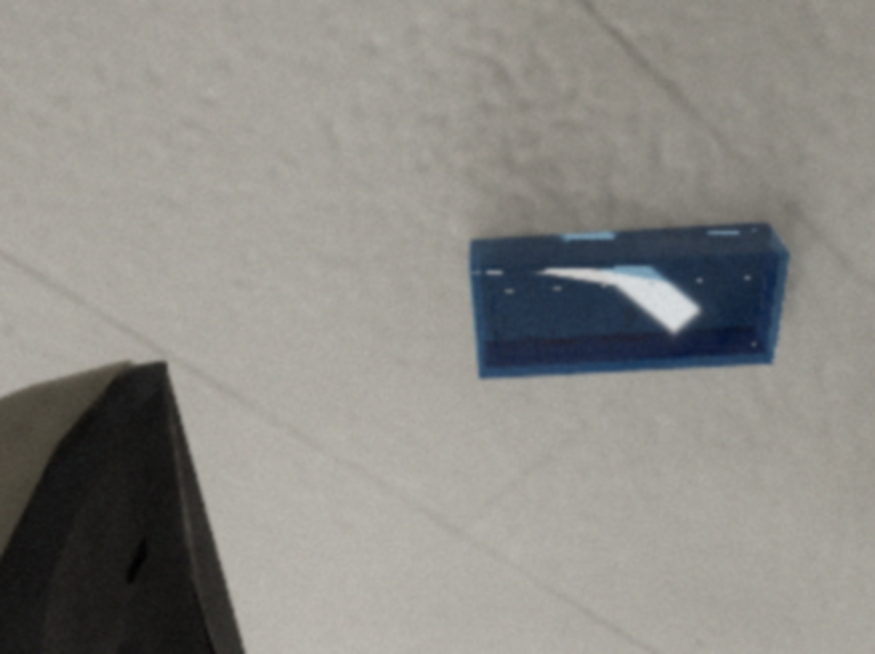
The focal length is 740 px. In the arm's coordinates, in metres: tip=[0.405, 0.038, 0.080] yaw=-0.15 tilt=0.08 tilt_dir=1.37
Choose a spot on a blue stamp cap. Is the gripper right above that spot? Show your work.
Blue stamp cap: pixel (714, 275)
Going straight down, the gripper lands at: (568, 295)
Error right in the picture ≈ 0.022 m
Error up in the picture ≈ 0.003 m
Picture right, in the arm's axes = (cos(yaw), sin(yaw)) = (cos(-0.15), sin(-0.15)) = (0.989, -0.149)
Picture up, in the arm's axes = (-sin(yaw), cos(yaw)) = (0.149, 0.989)
Move = error right × picture right + error up × picture up = 0.022 × (0.989, -0.149) + 0.003 × (0.149, 0.989) = (0.022, 0.000) m
Target = tip + move = (0.405, 0.038) + (0.022, 0.000) = (0.427, 0.038) m
Distance to move = √(0.022² + 0.000²) = 0.022 m
Lined up (within 0.02 m)? 0.022 ≥ 0.02, so no
